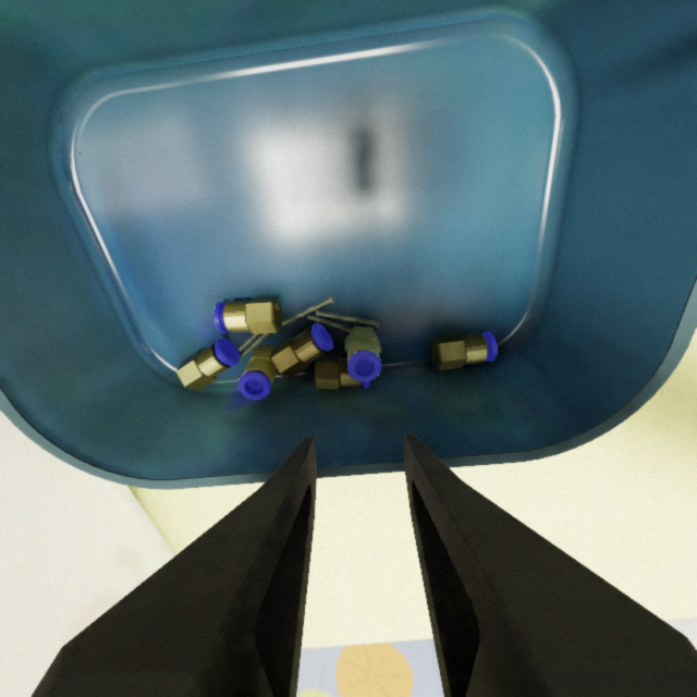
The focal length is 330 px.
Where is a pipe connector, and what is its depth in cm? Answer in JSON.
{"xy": [357, 342], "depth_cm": 15.3}
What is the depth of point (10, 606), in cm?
14.3
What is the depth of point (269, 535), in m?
0.06
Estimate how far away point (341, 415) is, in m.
0.16
